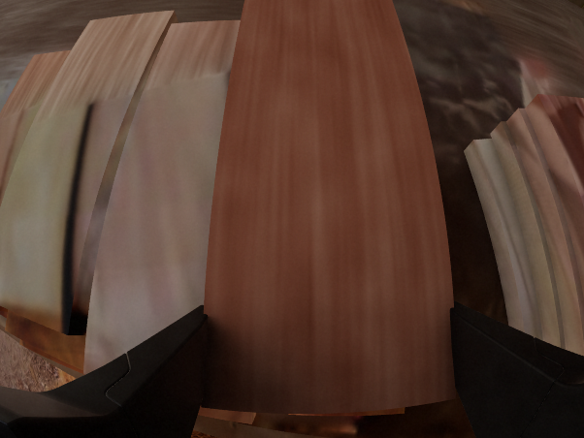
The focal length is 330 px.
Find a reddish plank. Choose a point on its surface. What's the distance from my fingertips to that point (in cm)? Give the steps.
Where the fingertips would meet: pixel (322, 322), depth ~ 9.4 cm
Reddish plank: pixel (318, 106), depth ~ 11.1 cm
Forward = object depth - fingertip depth = 11.1 - 9.4 = 1.7 cm
Right of the fingertips ~ 0.0 cm
Down from the fingertips ~ -6.9 cm
Distance = sqrt(forward**2 + right**2 + down**2) = sqrt(1.7**2 + 0.0**2 + (-6.9)**2) = 7.1 cm
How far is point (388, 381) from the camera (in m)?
0.076
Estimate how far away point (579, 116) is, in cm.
17.9
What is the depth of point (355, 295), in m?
0.086
